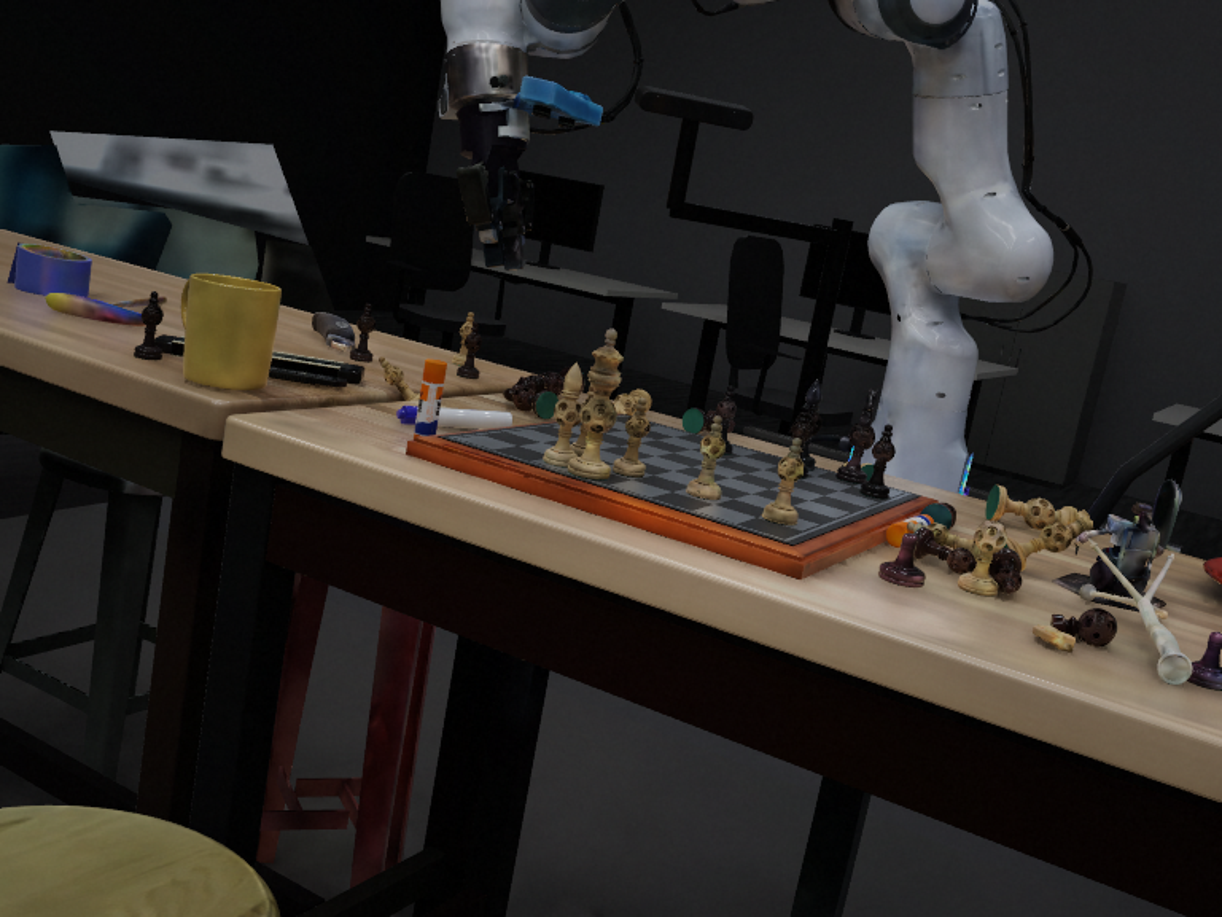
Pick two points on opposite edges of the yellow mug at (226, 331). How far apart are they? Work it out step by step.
True span ≈ 8.7 cm
Opposite edges: (183, 326), (275, 338)
Span in pixels = √((275 − 183)² + (338 − 326)²) = 93 px
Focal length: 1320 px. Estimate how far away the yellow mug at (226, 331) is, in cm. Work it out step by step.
Distance from the camera = focal length × true span / span in pixels = 1320 × 8.7 / 93 = 123.5 cm
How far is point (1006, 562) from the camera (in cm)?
107.5
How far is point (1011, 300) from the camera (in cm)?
156.5
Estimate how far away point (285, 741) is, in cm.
224.9
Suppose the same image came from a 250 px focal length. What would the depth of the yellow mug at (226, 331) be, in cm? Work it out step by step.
Distance from the camera = focal length × true span / span in pixels = 250 × 8.7 / 93 = 23.4 cm
